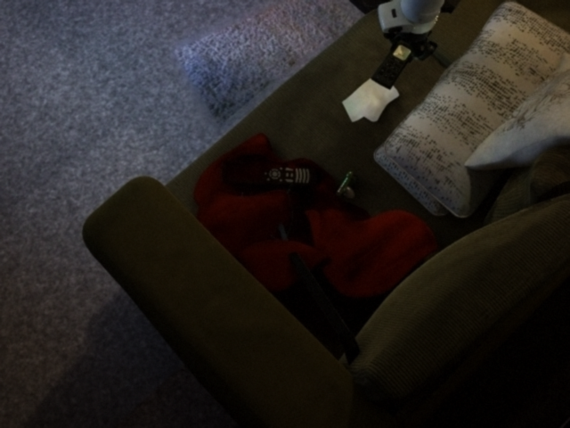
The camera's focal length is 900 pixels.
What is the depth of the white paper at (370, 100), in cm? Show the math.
Actual size ≈ 9.0 cm
Edges: (359, 87), (381, 113)
Apparent size = √((381 - 359)² + (113 - 87)²) = 34 px
Distance = focal length × actual size / apparent size = 900 × 9.0 / 34 = 238.2 cm
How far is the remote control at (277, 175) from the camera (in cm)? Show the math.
Actual size ≈ 23.1 cm
Edges: (221, 171), (316, 178)
Apparent size = √((316 - 221)² + (178 - 171)²) = 95 px
Distance = focal length × actual size / apparent size = 900 × 23.1 / 95 = 218.8 cm
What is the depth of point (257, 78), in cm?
282.8
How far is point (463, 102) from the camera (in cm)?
215.3
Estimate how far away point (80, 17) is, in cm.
293.2
